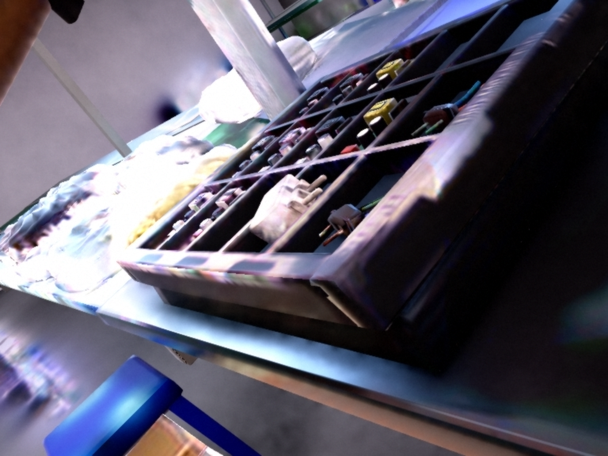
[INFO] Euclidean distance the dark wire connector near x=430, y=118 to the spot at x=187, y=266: 20.8 cm.
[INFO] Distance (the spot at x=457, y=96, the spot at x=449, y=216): 16.6 cm.
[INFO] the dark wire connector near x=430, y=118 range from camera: 36.9 cm.
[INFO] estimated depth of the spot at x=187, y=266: 40.1 cm.
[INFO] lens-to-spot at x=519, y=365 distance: 23.8 cm.
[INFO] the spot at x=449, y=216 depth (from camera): 27.8 cm.
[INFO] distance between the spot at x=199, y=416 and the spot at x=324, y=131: 95.0 cm.
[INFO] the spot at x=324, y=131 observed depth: 48.2 cm.
